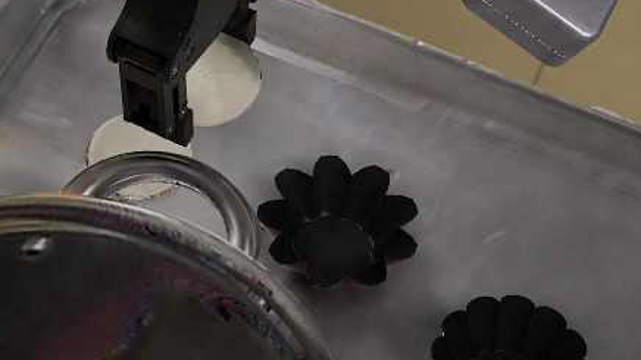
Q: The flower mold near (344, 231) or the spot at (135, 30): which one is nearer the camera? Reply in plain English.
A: Measured from the camera, the closer of the flower mold near (344, 231) and the spot at (135, 30) is the spot at (135, 30).
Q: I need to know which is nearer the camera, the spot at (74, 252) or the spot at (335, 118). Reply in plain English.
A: Comparing how far the spot at (74, 252) and the spot at (335, 118) are from the camera, the nearer is the spot at (74, 252).
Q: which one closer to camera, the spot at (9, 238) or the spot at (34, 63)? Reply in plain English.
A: Between the spot at (9, 238) and the spot at (34, 63), the one closer to the camera is the spot at (9, 238).
